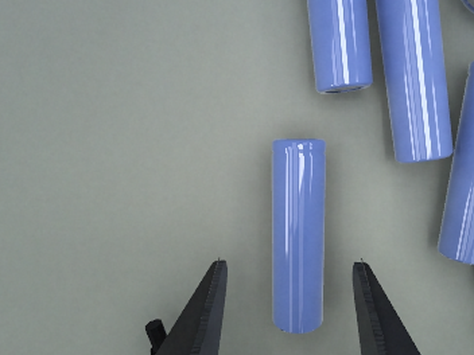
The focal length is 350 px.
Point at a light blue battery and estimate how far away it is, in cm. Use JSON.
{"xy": [300, 155], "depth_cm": 10.7}
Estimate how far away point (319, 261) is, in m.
0.117
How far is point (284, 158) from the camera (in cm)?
10.8
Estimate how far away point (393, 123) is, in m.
0.112
